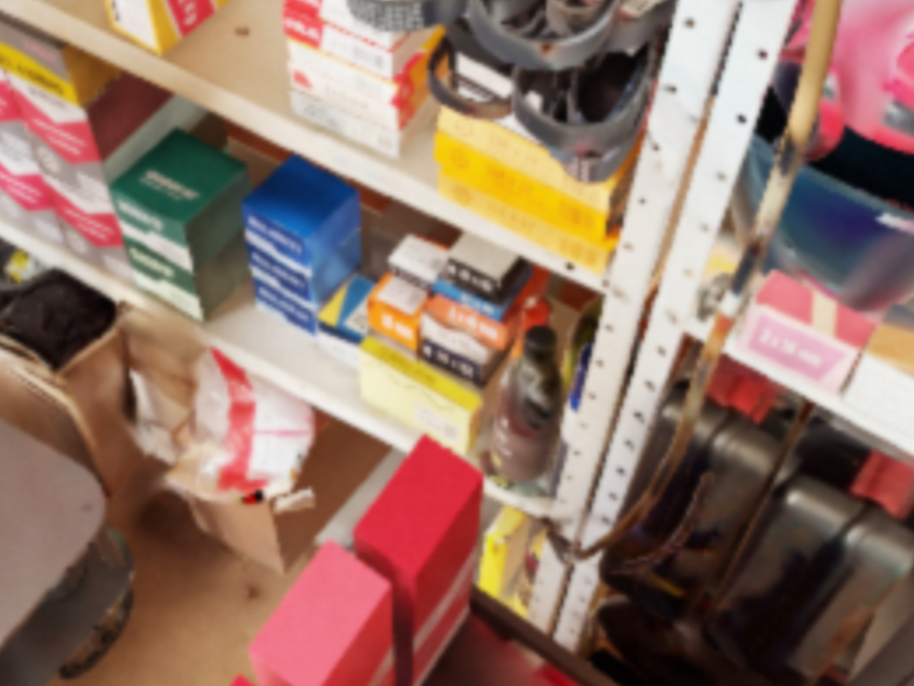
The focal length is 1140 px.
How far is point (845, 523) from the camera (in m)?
0.885
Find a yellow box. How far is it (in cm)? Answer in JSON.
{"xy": [383, 376], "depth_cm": 121.4}
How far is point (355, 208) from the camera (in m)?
1.222
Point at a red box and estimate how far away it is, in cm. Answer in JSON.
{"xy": [421, 505], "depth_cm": 60.0}
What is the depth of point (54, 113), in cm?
113.2
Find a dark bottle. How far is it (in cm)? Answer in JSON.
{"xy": [523, 397], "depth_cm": 109.9}
